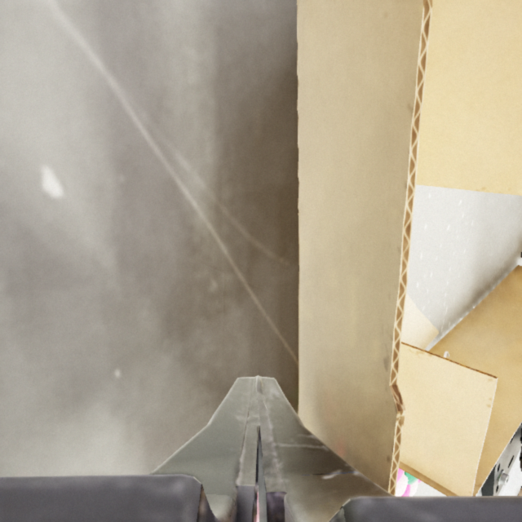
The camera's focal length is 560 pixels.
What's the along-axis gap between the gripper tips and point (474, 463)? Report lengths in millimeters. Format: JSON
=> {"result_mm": 16}
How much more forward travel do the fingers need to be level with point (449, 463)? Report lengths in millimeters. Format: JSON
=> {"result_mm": 20}
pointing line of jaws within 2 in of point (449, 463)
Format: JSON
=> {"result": false}
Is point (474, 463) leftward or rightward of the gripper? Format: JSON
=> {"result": "right"}
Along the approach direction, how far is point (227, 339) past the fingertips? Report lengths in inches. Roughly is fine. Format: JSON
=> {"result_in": 1}
